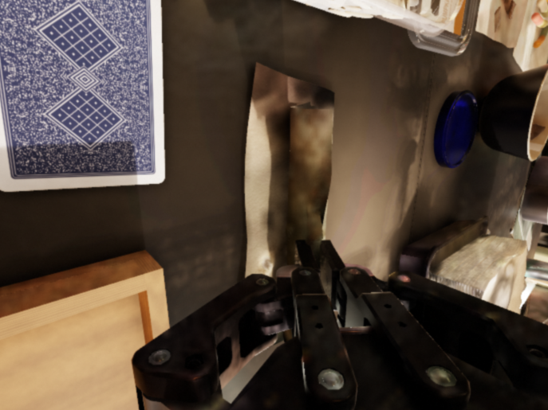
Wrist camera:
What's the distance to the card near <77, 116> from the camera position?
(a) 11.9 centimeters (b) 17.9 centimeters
(a) 11.9 centimeters
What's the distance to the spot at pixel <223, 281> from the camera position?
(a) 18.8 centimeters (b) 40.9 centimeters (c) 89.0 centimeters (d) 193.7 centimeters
(a) 18.8 centimeters
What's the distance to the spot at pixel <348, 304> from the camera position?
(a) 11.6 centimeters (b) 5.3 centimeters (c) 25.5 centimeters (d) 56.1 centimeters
(a) 11.6 centimeters
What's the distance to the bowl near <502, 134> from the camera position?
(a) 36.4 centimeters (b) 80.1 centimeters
(a) 36.4 centimeters
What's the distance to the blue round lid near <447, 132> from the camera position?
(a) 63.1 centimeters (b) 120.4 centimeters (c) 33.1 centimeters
(c) 33.1 centimeters
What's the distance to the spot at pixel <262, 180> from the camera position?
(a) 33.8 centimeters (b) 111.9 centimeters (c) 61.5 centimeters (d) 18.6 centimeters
(d) 18.6 centimeters
